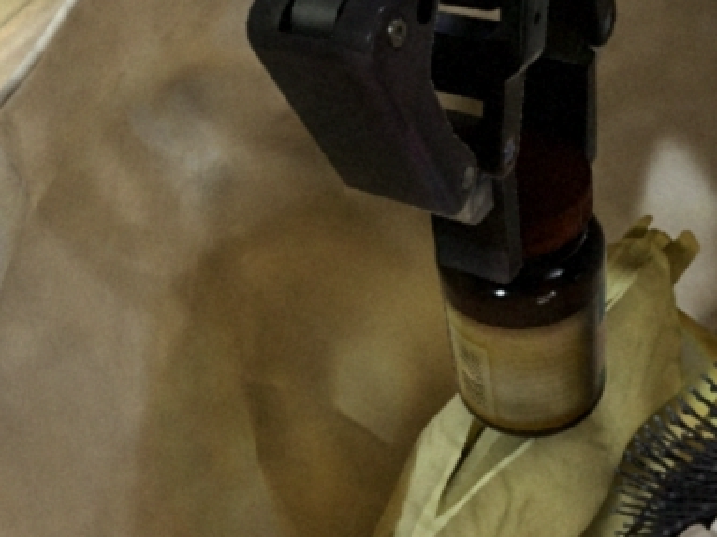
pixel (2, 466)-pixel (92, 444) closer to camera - pixel (2, 466)
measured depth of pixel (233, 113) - 28.9 cm
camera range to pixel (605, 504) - 37.1 cm
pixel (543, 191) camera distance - 25.8 cm
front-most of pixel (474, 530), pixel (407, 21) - pixel (407, 21)
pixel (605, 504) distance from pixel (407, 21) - 25.3 cm
